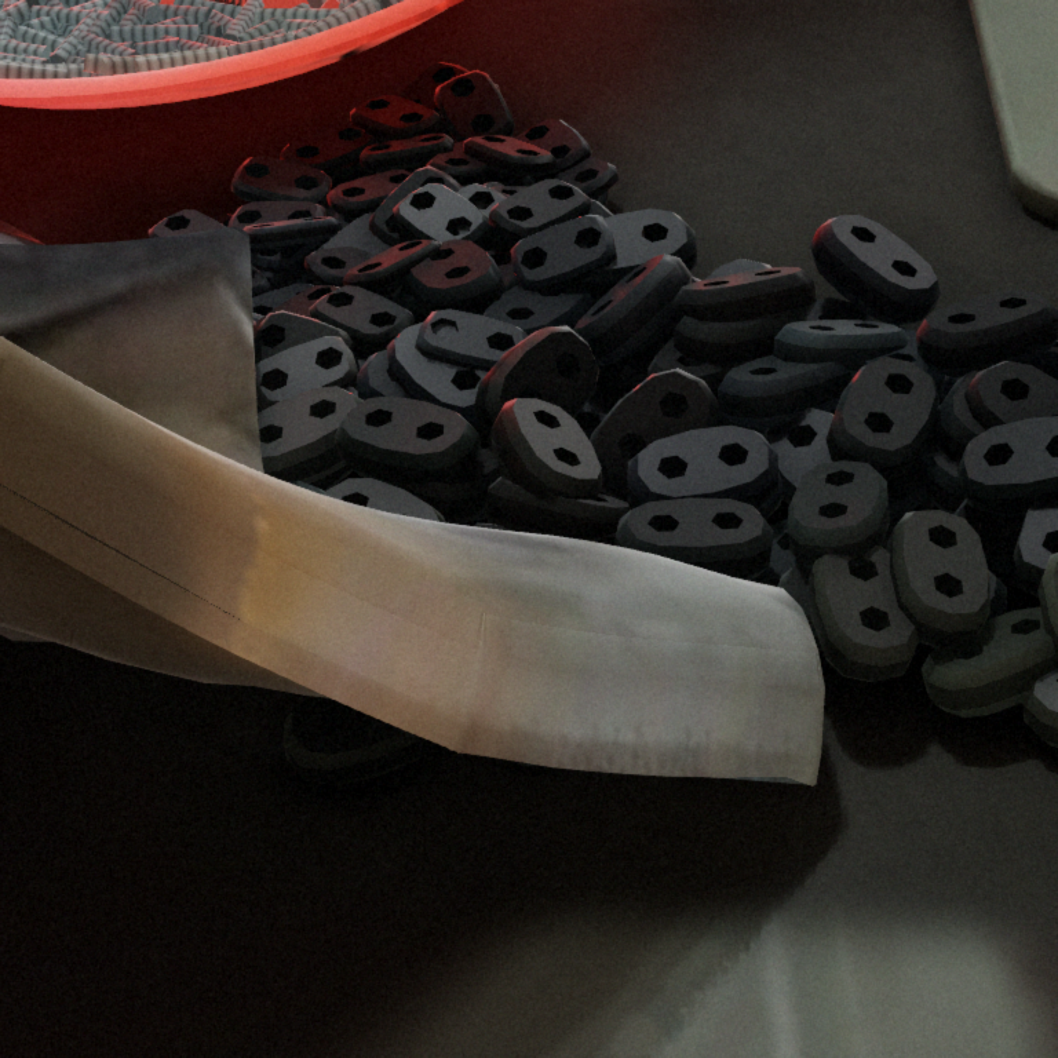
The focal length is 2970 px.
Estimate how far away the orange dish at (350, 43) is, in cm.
54.1
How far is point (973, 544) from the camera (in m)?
0.411
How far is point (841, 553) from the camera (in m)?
0.409
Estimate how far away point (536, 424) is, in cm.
42.9
